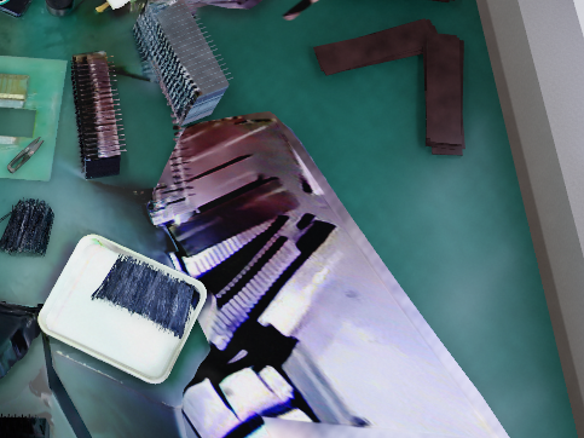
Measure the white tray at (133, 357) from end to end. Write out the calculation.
Physical size ≈ 28.4 cm
Endpoints: (59, 277), (187, 338)
Apparent size = √((187 − 59)² + (338 − 277)²) = 142 px
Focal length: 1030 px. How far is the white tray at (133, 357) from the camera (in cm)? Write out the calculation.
Depth = focal length × physical size / apparent size = 1030 × 28.4 / 142 = 206.0 cm
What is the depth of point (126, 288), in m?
2.06
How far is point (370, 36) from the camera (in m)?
2.30
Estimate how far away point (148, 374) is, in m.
2.00
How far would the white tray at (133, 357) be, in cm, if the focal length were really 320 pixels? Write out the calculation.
Depth = focal length × physical size / apparent size = 320 × 28.4 / 142 = 64.0 cm
